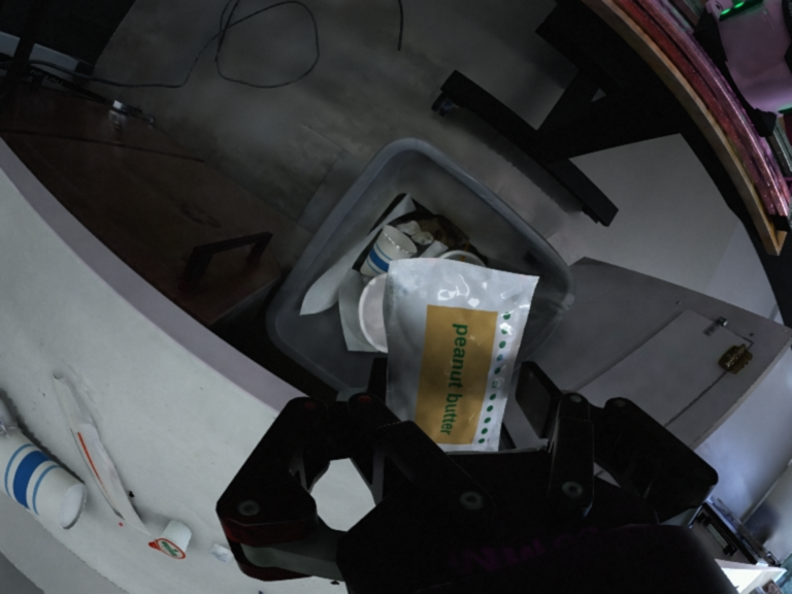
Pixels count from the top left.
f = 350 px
required lateral move for the long wrapper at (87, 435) ... left
Up/down to aim the jaws at the long wrapper (camera frame) ... down
the long wrapper along-axis offset from fingertips ... 0.023 meters
